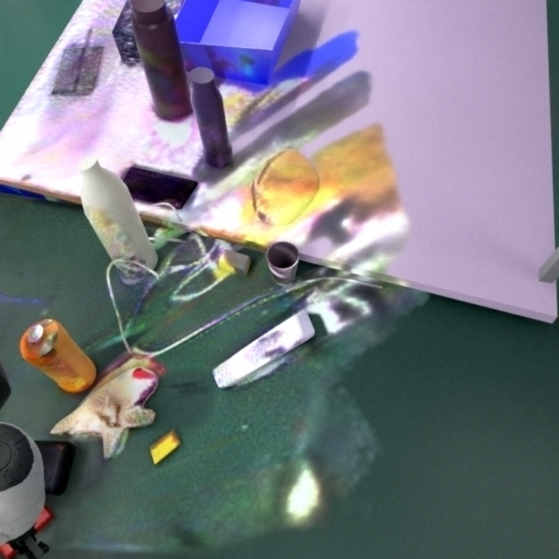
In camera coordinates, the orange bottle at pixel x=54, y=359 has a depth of 75.6 cm.
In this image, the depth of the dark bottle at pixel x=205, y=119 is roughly 95.3 cm.
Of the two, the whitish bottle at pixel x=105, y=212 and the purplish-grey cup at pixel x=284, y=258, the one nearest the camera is the whitish bottle.
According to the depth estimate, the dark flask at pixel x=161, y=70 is 101.7 cm from the camera.
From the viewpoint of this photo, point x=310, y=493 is 80.6 cm away.
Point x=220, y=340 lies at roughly 93.1 cm from the camera.
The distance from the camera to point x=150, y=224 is 105.4 cm.
